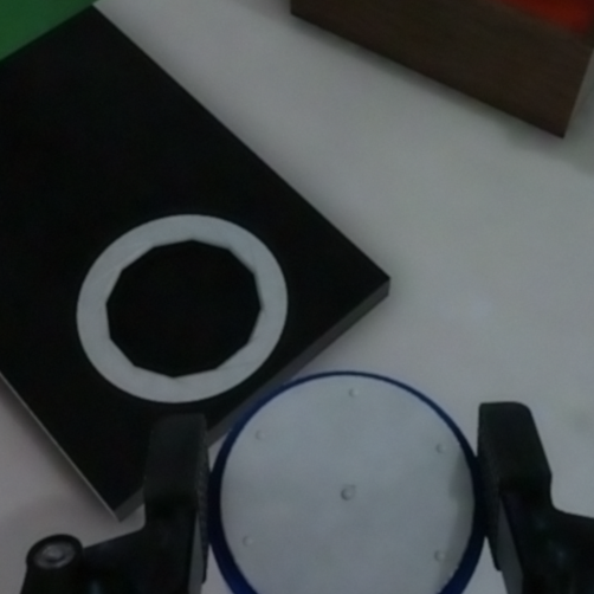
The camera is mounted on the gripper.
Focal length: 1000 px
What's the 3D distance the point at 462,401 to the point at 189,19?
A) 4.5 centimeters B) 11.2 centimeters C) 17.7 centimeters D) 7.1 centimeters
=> C
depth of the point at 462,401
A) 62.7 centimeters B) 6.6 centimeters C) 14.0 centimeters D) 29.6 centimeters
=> D
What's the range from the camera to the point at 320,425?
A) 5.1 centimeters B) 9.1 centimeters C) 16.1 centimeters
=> C
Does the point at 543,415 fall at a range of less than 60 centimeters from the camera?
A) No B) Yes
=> B
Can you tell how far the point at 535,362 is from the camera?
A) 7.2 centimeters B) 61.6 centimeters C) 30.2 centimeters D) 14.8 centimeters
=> C
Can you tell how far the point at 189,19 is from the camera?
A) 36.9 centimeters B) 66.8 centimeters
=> A
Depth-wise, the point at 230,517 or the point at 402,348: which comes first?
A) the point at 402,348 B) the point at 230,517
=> B
